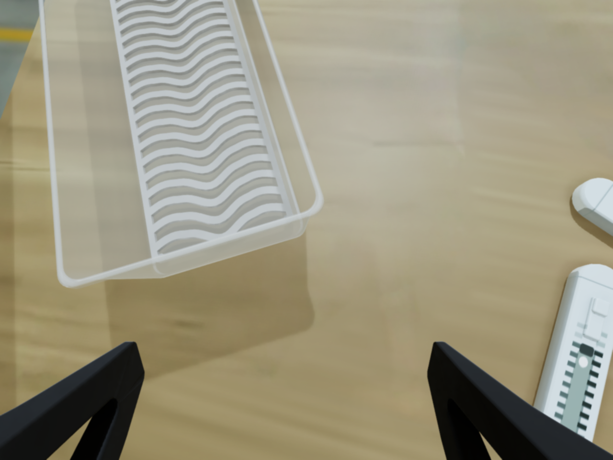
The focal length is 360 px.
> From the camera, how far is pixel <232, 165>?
21.3 cm
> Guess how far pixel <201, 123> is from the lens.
22.3 cm
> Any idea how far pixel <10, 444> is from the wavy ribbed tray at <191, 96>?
21.1 cm
